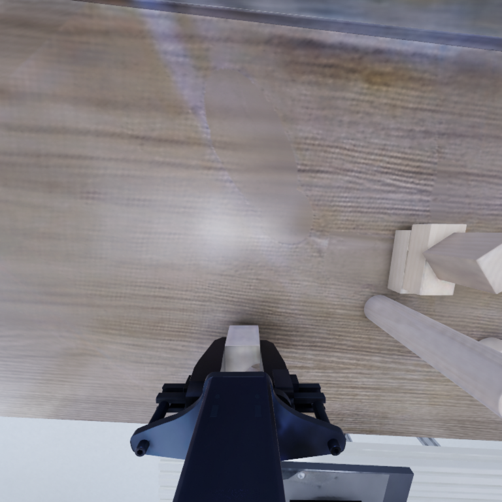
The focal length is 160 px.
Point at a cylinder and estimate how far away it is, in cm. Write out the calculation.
Position in the image: (447, 346)
Edge pixels: (430, 364), (455, 330)
Apparent span = sqrt((455 - 430)^2 + (364 - 330)^2) = 42 px
Physical span ≈ 2.8 cm
Distance = focal length * physical span / apparent span = 160 * 2.8 / 42 = 10.7 cm
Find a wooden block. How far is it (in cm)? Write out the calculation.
Position in the image: (245, 354)
Edge pixels: (224, 348), (259, 348)
Apparent span = 259 - 224 = 35 px
Physical span ≈ 2.8 cm
Distance = focal length * physical span / apparent span = 160 * 2.8 / 35 = 12.8 cm
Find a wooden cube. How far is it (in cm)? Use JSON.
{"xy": [474, 261], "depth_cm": 9.7}
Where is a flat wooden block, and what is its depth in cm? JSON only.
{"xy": [429, 282], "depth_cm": 13.1}
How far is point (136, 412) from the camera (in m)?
0.18
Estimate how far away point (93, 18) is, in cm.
12.8
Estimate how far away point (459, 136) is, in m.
0.14
